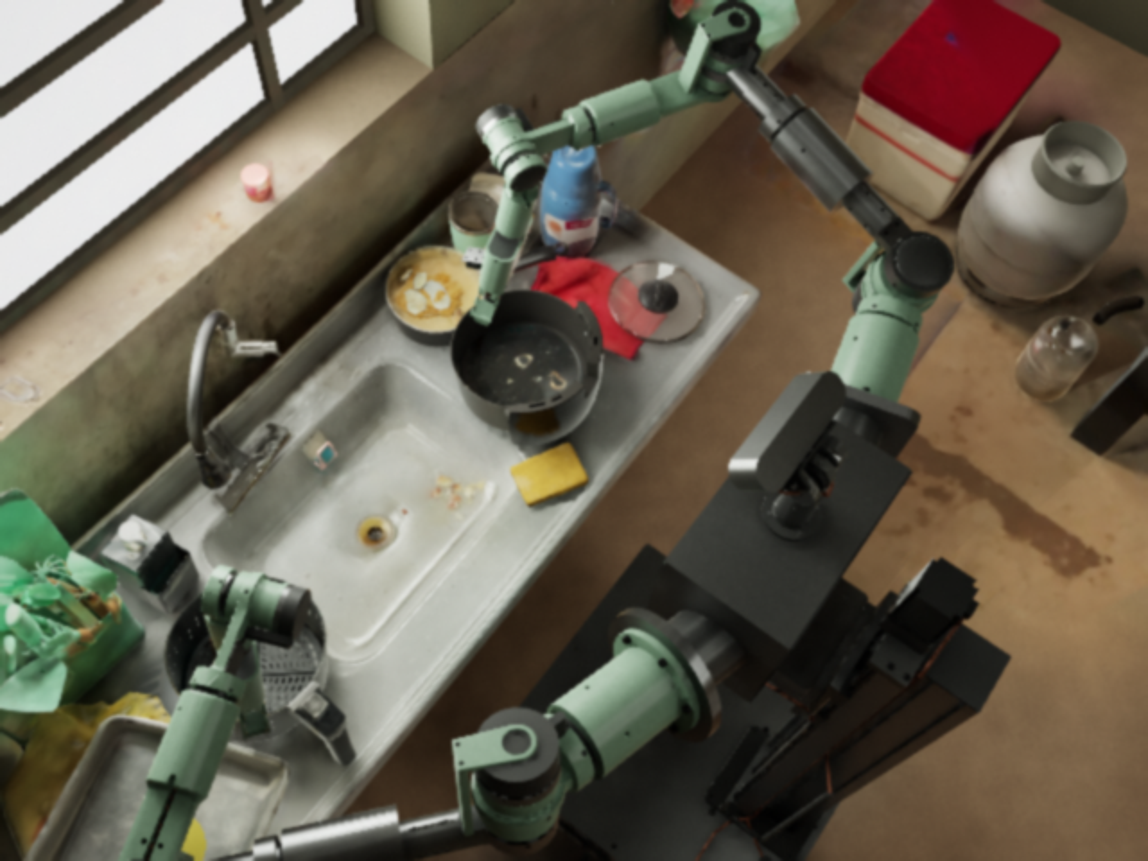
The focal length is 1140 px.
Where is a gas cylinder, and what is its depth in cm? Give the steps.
Position in the image: (1034, 205)
Edge pixels: (980, 297), (1105, 131)
Size in pixels = √((1105 − 980)² + (297 − 131)²) = 208 px
Actual size ≈ 51.5 cm
Depth = focal length × actual size / size in pixels = 1140 × 51.5 / 208 = 282.3 cm
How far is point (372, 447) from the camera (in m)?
1.978
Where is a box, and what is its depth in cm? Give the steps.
Position in the image: (983, 63)
Edge pixels: (880, 186), (1000, 5)
Size in pixels = √((1000 − 880)² + (186 − 5)²) = 217 px
Actual size ≈ 58.3 cm
Depth = focal length × actual size / size in pixels = 1140 × 58.3 / 217 = 306.3 cm
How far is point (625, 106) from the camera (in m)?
1.501
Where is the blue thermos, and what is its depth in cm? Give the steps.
Position in the image: (567, 228)
Edge pixels: (540, 218), (613, 218)
Size in pixels = 613 − 540 = 73 px
Actual size ≈ 13.1 cm
Depth = focal length × actual size / size in pixels = 1140 × 13.1 / 73 = 204.6 cm
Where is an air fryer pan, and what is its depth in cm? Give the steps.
Position in the image: (544, 377)
Edge pixels: (526, 289), (526, 446)
Size in pixels = 446 − 289 = 157 px
Actual size ≈ 26.7 cm
Depth = focal length × actual size / size in pixels = 1140 × 26.7 / 157 = 193.9 cm
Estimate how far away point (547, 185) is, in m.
1.914
